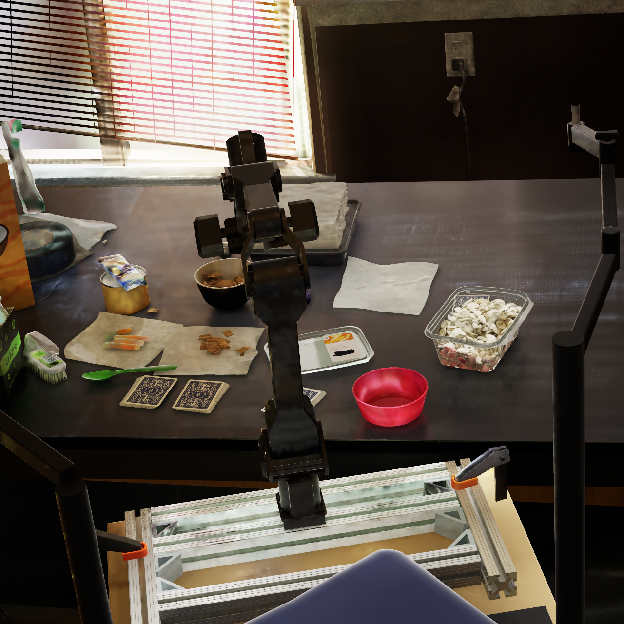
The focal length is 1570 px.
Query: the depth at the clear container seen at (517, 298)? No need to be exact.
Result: Somewhere near 2.6 m.
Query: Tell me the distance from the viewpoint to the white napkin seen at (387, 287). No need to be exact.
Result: I'd estimate 2.8 m.
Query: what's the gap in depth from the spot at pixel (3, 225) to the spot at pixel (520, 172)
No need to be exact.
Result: The spot at pixel (520, 172) is 1.0 m farther back.
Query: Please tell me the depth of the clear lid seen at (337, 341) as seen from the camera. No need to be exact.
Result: I'd say 2.7 m.
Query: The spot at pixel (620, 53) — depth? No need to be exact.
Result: 3.6 m from the camera.
